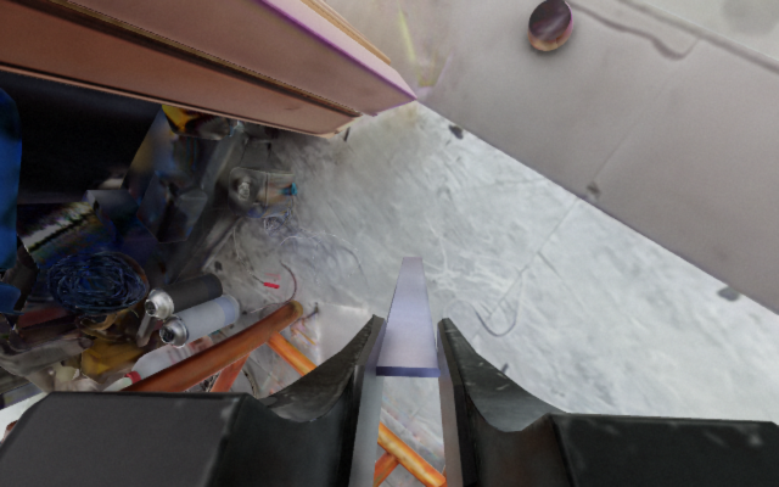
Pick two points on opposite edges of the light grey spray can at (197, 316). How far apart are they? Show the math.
Real size: about 5.8 cm
Edge pixels: (193, 306), (204, 335)
Size in the image = sqrt((204 - 193)^2 + (335 - 306)^2) = 31 px
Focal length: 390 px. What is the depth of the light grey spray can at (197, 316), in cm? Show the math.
Distance from the camera = focal length * real size / size in the image = 390 * 5.8 / 31 = 73.0 cm
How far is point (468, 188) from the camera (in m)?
0.58
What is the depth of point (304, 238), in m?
0.70
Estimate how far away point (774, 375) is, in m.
0.47
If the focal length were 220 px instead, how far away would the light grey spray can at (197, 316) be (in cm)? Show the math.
Distance from the camera = focal length * real size / size in the image = 220 * 5.8 / 31 = 41.2 cm
